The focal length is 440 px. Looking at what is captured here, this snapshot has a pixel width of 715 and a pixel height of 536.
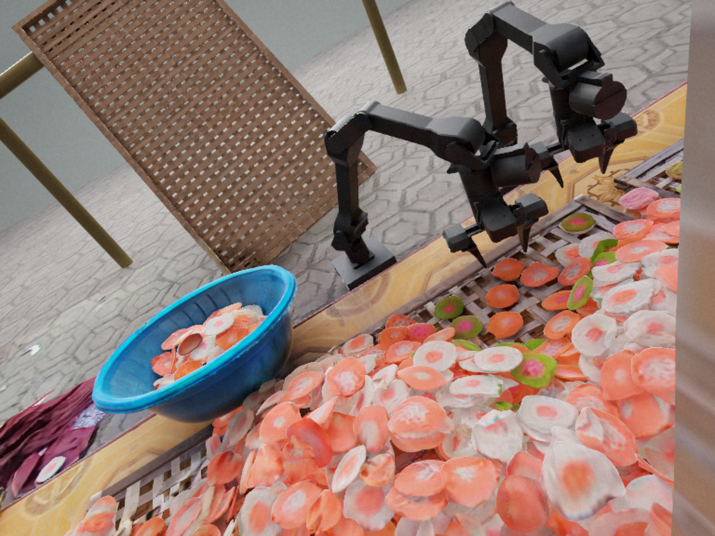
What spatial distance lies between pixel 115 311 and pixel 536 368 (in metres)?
1.597

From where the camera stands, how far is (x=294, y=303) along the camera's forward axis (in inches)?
49.78

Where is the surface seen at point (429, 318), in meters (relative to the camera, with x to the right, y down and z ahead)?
(0.145, 0.102, 0.888)

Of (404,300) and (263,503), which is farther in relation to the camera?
(404,300)

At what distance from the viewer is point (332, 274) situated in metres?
1.302

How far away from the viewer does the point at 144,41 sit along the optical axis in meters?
1.551

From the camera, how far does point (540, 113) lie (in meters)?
1.502

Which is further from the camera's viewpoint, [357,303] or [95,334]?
[95,334]

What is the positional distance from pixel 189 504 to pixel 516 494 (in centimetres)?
52.6

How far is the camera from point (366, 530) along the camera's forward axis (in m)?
0.494

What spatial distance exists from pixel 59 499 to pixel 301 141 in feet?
3.856

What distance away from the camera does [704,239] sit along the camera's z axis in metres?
0.099

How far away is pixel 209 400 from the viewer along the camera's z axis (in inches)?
31.85

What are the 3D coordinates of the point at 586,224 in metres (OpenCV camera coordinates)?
(0.452, -0.086, 0.872)

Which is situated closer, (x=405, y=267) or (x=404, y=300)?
(x=404, y=300)

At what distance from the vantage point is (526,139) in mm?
1414

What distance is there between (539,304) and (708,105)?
76.9 centimetres
